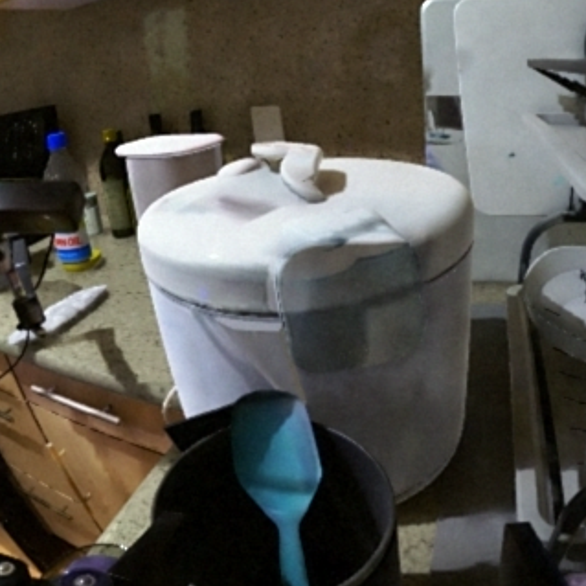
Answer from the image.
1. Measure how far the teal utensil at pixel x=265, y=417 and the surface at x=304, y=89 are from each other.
Straight line: 32.8 in.
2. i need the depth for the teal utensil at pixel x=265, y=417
8.9 in from the camera.
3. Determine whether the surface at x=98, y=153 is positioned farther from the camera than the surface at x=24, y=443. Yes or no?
Yes
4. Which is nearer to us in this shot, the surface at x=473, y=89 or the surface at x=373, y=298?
It looks like the surface at x=373, y=298 is nearer.
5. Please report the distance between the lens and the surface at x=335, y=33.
32.7 in from the camera.
